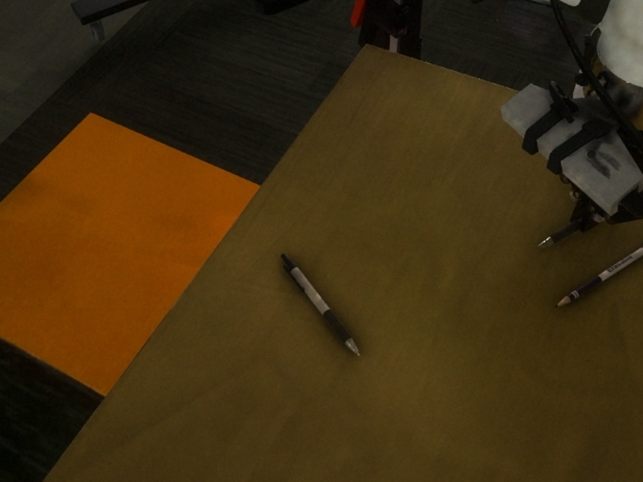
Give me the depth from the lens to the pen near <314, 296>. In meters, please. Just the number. 0.8
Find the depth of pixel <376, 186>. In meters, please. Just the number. 0.9
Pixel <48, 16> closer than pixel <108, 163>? No
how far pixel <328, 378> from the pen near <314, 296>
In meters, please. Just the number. 0.1
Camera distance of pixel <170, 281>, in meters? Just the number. 1.7
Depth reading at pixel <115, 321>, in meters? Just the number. 1.7
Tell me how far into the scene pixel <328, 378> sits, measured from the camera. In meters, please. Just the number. 0.8
